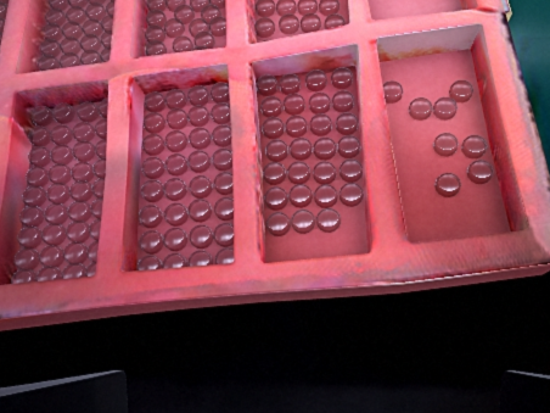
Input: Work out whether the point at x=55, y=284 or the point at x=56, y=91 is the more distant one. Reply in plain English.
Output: The point at x=56, y=91 lies farther out.
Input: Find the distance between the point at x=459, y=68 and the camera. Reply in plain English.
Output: Roughly 29.9 cm.
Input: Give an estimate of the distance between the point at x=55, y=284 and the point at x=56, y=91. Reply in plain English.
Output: Just about 13.6 cm.
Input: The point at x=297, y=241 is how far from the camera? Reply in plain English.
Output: It's roughly 27.0 cm from the lens.
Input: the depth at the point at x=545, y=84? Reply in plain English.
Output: 29.3 cm, roughly.
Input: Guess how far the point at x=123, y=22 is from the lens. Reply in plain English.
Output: 32.6 cm.
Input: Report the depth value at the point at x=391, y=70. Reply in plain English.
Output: Roughly 30.6 cm from the viewpoint.
